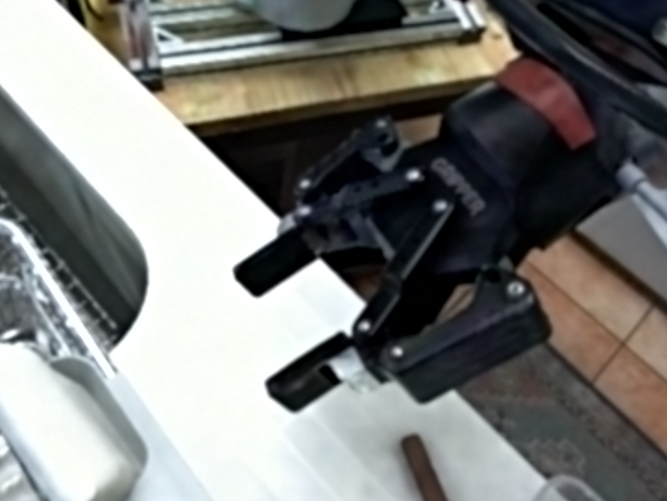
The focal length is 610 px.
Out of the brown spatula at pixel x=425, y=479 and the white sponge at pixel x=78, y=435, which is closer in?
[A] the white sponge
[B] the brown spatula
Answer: A
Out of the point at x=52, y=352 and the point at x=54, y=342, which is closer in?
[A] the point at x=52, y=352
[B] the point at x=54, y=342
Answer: B
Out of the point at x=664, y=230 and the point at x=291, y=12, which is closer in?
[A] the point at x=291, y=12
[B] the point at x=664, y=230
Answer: B
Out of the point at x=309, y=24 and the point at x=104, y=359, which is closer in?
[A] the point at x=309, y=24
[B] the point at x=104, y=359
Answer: B
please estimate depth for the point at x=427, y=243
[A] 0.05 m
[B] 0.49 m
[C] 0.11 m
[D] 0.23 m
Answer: D
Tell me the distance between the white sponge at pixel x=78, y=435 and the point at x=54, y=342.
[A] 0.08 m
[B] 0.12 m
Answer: B
